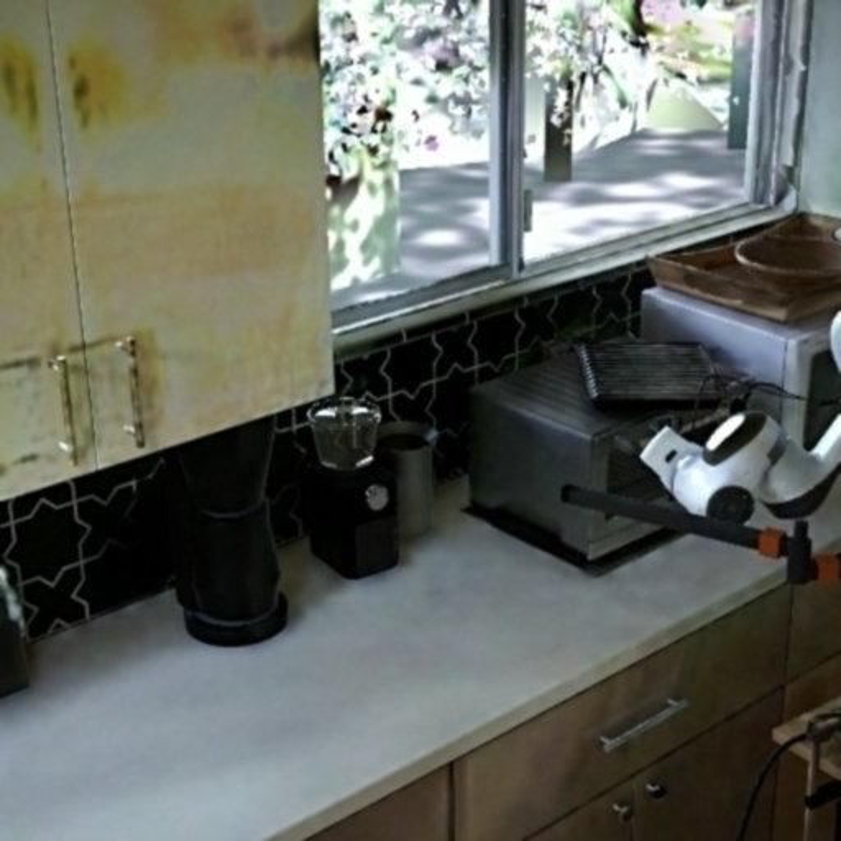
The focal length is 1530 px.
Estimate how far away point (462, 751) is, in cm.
219.1
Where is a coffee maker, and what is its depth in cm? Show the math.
Position in the image: (238, 564)
Edges: (171, 535), (270, 528)
Span in the image = sqrt((270 - 171)**2 + (535 - 528)**2) = 99 px
Physical span ~ 16.2 cm
Depth = focal length * physical span / span in the image = 1530 * 16.2 / 99 = 250.4 cm
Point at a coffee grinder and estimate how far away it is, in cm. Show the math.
Position in the image: (340, 526)
Edges: (347, 397), (356, 579)
Span in the image = sqrt((356 - 347)**2 + (579 - 397)**2) = 182 px
Physical span ~ 31.3 cm
Depth = focal length * physical span / span in the image = 1530 * 31.3 / 182 = 263.1 cm
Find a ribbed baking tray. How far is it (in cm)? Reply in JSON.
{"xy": [633, 381], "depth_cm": 265.8}
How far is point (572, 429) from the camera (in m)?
2.55
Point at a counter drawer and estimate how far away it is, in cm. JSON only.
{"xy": [583, 738], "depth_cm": 238.4}
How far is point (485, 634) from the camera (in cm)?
243.5
